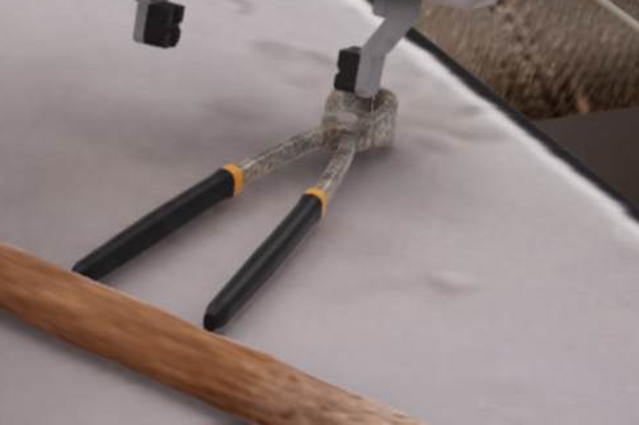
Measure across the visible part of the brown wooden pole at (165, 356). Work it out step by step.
Real span ≈ 2.5 cm
Edges: (155, 380), (182, 318)
Span in pixels = √((182 - 155)² + (380 - 318)²) = 68 px
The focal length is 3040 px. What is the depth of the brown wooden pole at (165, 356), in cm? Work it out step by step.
Depth = focal length · real span / span in pixels = 3040 · 2.5 / 68 = 111.8 cm
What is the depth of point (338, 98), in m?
1.32
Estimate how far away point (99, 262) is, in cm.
117.3
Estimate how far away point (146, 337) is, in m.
1.10
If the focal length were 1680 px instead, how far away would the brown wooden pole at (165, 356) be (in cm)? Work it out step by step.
Depth = focal length · real span / span in pixels = 1680 · 2.5 / 68 = 61.8 cm
